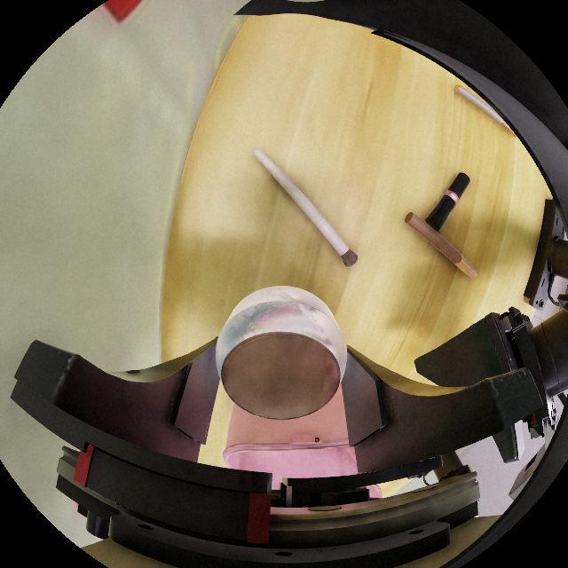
the black lipstick at (434,216) z-depth = 19.2 cm.
the makeup brush at (305,205) z-depth = 19.4 cm.
point (464,157) z-depth = 18.3 cm.
the slender cosmetic tube at (454,258) z-depth = 20.7 cm.
point (201,121) z-depth = 17.6 cm.
point (504,305) z-depth = 24.3 cm.
Distance (the black lipstick at (434,216), the makeup brush at (305,205)) = 13.4 cm.
